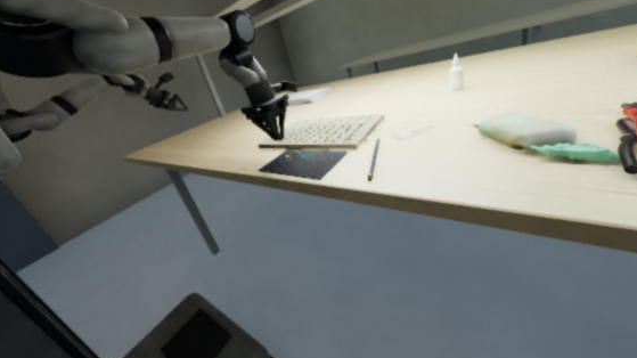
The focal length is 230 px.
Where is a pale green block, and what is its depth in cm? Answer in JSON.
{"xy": [539, 132], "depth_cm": 32.2}
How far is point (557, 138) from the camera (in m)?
0.315
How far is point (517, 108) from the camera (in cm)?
46.7
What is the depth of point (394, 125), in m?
0.559
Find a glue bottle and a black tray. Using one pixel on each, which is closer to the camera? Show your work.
Glue bottle: pixel (458, 79), depth ≈ 66.7 cm
Black tray: pixel (292, 168), depth ≈ 48.7 cm
Depths: 48.7 < 66.7
Answer: black tray
